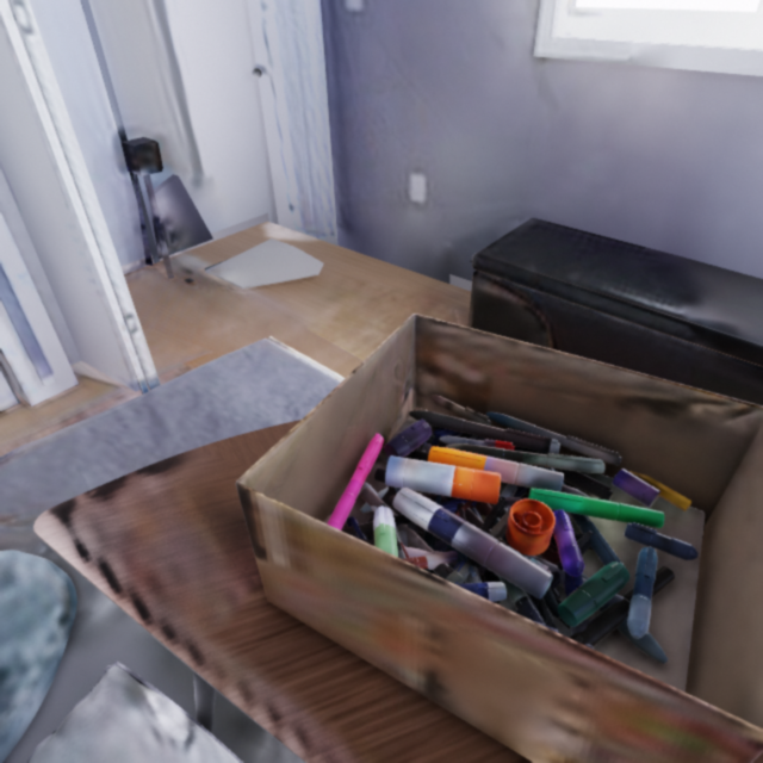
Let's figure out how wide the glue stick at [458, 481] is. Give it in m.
About 0.019 metres.

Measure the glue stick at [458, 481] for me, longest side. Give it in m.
About 0.072 metres.

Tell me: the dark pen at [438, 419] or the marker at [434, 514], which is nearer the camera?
The marker.

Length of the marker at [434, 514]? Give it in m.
About 0.101 metres.

